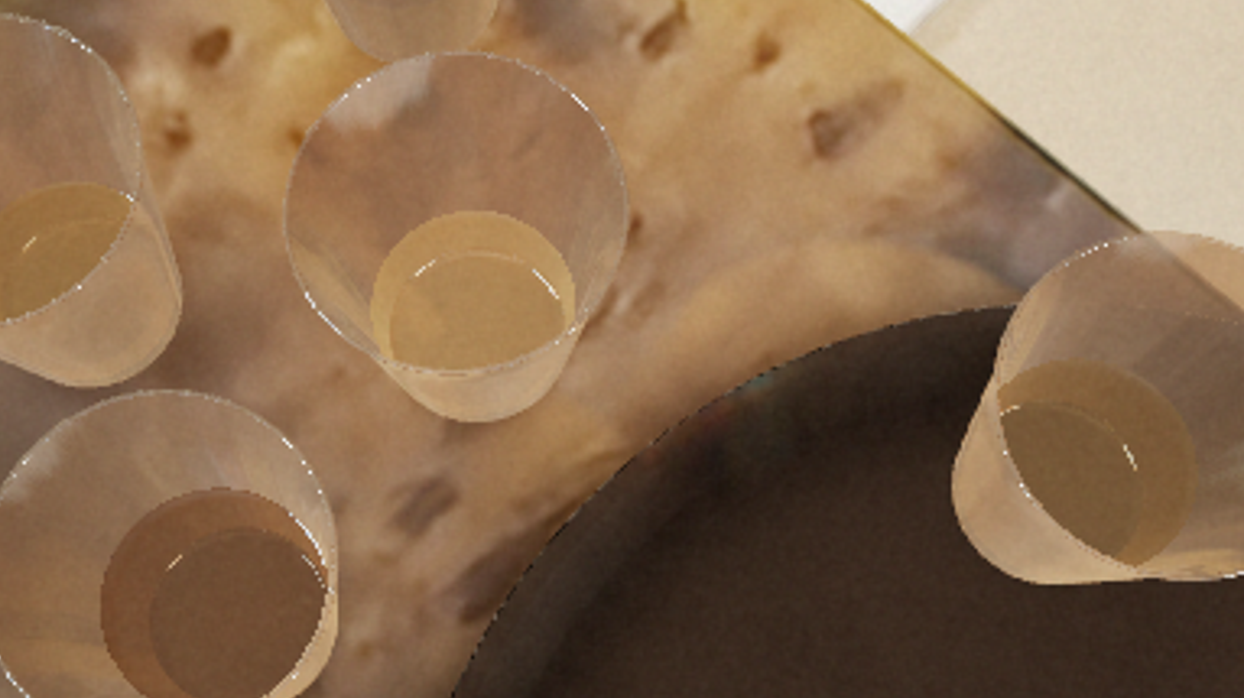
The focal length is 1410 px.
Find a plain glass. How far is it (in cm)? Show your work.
Pixel: (1157, 469)
Endpoints: (1156, 230), (1156, 577)
Apparent span = 577 - 230 = 347 px
Physical span ≈ 8.2 cm
Distance = focal length * physical span / apparent span = 1410 * 8.2 / 347 = 33.3 cm
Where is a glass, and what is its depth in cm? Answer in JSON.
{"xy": [1, 245], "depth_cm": 38.5}
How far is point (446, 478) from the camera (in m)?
0.39
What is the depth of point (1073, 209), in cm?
40.2
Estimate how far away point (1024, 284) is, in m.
0.40
